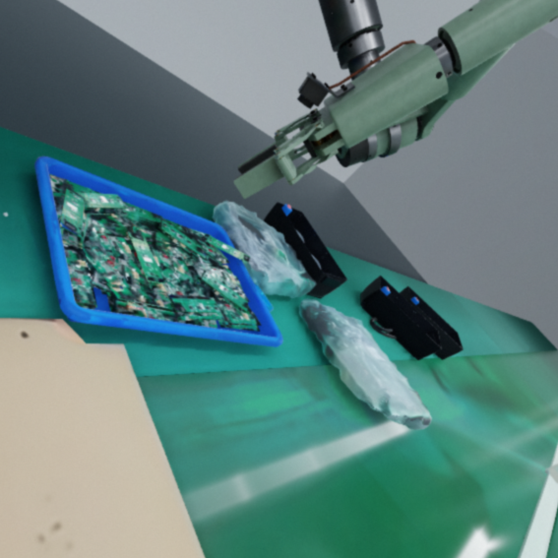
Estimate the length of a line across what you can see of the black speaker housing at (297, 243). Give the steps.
True span ≈ 23.1 cm
Edge pixels: (273, 206), (330, 292)
Apparent span = sqrt((330 - 273)^2 + (292 - 206)^2) = 103 px
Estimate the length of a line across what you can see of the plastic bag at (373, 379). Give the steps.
True span ≈ 27.7 cm
Edge pixels: (310, 299), (414, 430)
Apparent span = sqrt((414 - 310)^2 + (430 - 299)^2) = 167 px
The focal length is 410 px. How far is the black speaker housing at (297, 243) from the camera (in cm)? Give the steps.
Depth = focal length * true span / apparent span = 410 * 23.1 / 103 = 92.0 cm
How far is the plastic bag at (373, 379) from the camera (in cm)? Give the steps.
Depth = focal length * true span / apparent span = 410 * 27.7 / 167 = 68.0 cm
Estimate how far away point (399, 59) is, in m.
0.376
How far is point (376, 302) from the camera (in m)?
1.030
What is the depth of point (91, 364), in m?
0.377
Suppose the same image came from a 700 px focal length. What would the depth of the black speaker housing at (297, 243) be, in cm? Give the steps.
Depth = focal length * true span / apparent span = 700 * 23.1 / 103 = 157.0 cm
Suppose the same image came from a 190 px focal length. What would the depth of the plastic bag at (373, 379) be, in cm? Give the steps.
Depth = focal length * true span / apparent span = 190 * 27.7 / 167 = 31.5 cm
